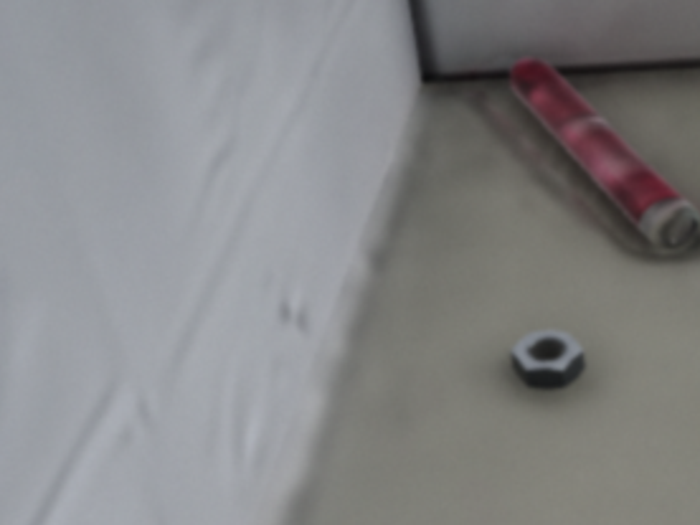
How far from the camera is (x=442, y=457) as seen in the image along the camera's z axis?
0.232 metres

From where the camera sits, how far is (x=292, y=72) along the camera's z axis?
0.826ft

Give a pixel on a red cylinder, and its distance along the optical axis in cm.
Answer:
(604, 155), 29.4 cm

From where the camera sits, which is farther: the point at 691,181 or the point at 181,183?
the point at 691,181

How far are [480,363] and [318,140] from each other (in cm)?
6.1

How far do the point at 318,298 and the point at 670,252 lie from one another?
78mm

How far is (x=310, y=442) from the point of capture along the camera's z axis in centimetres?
24.2

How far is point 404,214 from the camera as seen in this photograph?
0.308 metres

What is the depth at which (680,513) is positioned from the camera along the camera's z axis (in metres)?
0.212

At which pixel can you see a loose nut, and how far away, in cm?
(544,353), 24.9 cm

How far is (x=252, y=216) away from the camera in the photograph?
0.748 feet

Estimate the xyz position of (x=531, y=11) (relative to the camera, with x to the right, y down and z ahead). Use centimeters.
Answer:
(5.0, -7.1, 34.6)

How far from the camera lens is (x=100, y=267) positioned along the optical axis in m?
0.168

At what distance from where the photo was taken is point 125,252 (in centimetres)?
17.6

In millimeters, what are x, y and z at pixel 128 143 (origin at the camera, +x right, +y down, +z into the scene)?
(-33, -18, 176)

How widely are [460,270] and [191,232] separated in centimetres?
9.8

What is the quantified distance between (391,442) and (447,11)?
15.8cm
